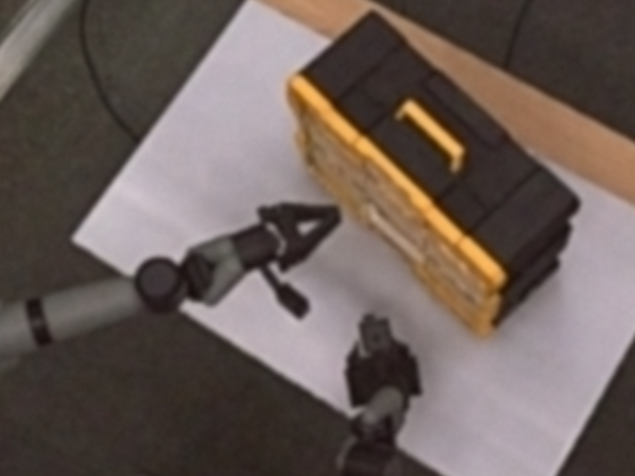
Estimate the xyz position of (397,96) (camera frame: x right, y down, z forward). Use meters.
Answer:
(0.105, -0.187, 1.794)

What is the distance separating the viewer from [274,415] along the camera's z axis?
264.1 cm

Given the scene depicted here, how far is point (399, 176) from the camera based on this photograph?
1749 mm

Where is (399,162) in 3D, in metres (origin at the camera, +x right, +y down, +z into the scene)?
(0.106, -0.097, 1.756)

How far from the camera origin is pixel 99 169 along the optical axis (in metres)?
2.836

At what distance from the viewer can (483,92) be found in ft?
7.027

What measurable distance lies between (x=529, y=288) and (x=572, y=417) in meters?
0.194

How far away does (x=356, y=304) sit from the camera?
2024 millimetres

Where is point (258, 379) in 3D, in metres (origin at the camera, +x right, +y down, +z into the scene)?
(-0.115, 0.273, 2.667)

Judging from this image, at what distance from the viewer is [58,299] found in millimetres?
1751

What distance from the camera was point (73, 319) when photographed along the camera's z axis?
1746mm

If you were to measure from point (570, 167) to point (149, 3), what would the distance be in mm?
1216

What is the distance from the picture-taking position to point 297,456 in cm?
261.3

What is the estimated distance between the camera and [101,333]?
2.720 meters
